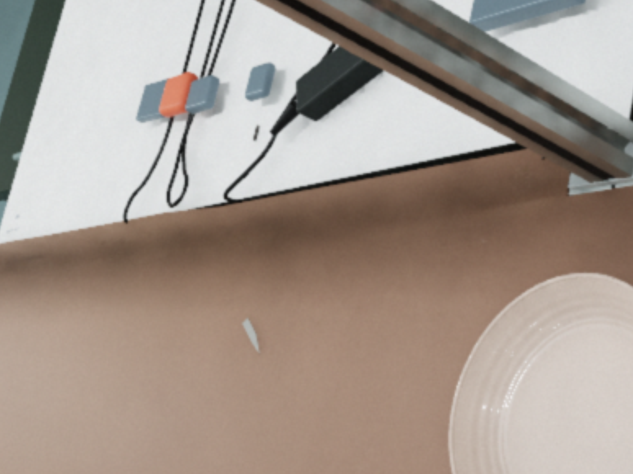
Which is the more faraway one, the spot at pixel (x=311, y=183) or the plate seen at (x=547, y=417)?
The spot at pixel (x=311, y=183)
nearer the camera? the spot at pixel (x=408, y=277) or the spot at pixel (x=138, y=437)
The spot at pixel (x=408, y=277)
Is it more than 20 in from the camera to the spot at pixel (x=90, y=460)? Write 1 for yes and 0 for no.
1
